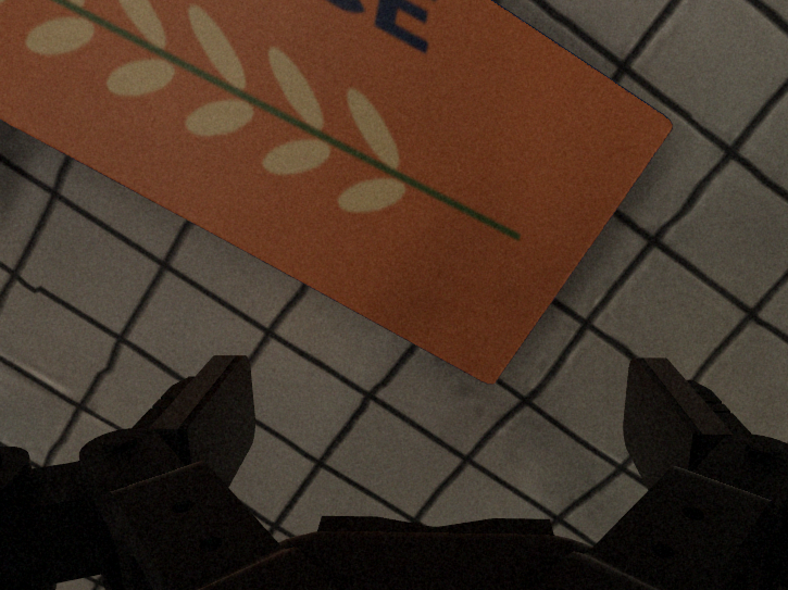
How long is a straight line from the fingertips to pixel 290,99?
About 88 millimeters

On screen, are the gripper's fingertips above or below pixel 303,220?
Below

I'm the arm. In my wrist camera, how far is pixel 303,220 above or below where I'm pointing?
Up 31 millimeters

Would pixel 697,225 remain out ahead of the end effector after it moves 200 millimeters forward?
No

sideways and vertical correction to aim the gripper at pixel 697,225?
Right 91 millimeters, up 22 millimeters

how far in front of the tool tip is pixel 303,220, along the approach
About 45 millimeters

